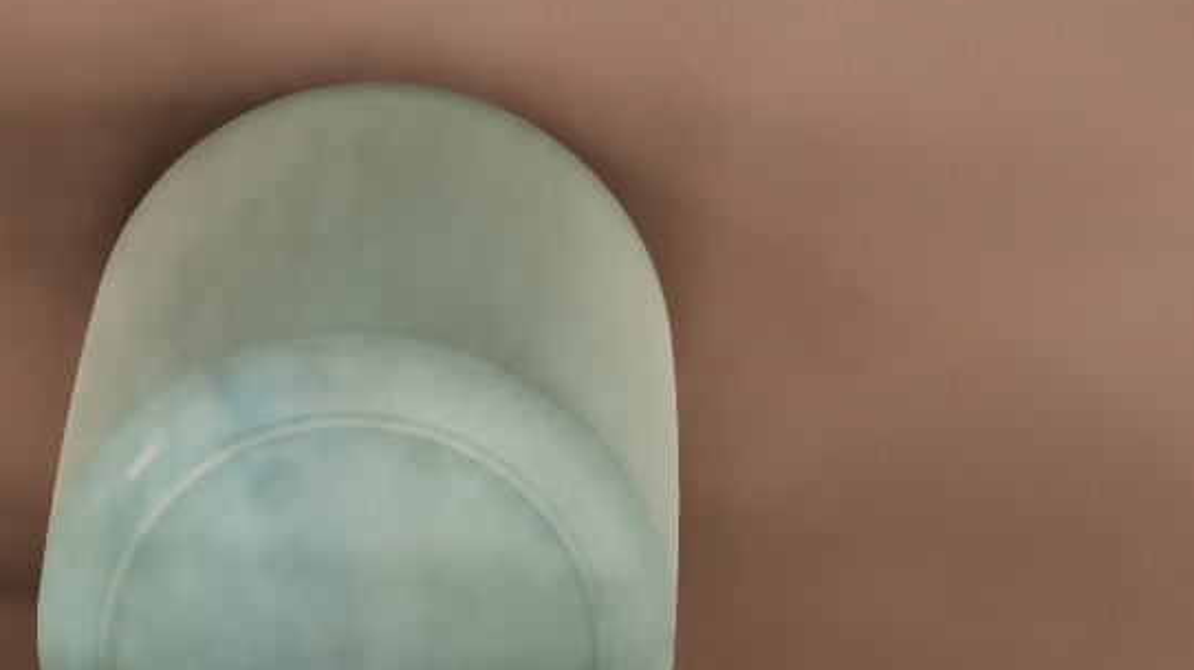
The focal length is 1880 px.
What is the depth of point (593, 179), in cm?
23.9
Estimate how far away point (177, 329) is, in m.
0.178
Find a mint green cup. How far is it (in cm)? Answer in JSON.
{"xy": [333, 589], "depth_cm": 16.4}
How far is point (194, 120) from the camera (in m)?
0.244
